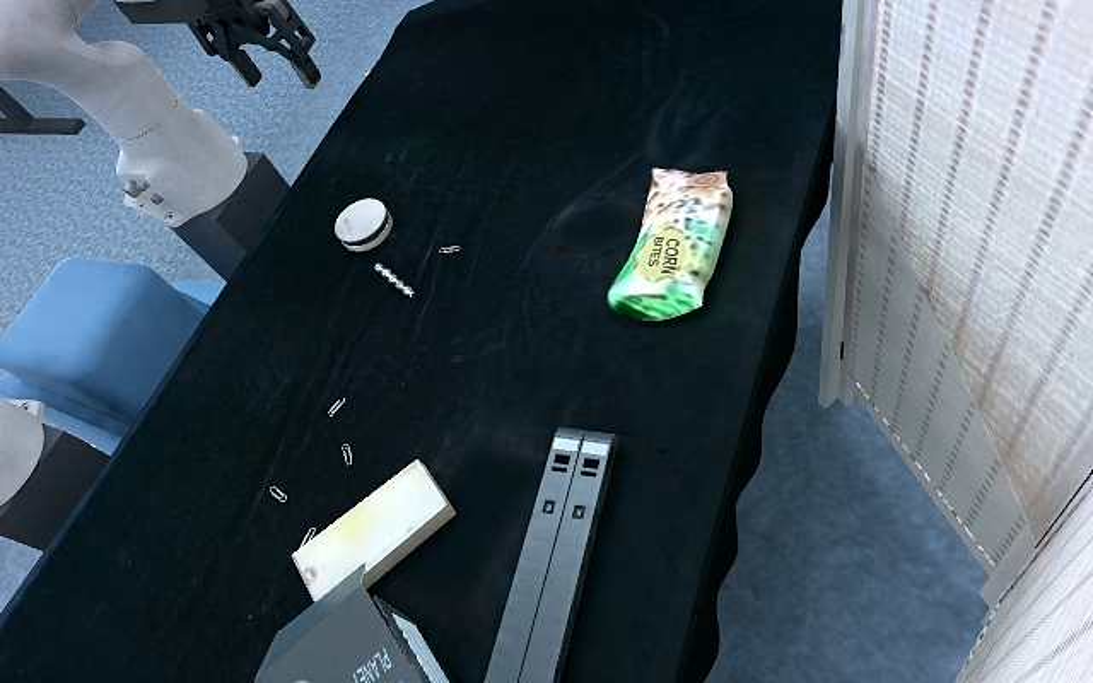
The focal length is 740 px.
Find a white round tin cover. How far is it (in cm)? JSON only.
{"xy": [359, 212], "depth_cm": 99.0}
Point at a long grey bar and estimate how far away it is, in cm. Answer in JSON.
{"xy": [561, 567], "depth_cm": 65.2}
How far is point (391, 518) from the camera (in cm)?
72.6
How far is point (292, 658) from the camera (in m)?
0.58
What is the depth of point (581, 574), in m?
0.66
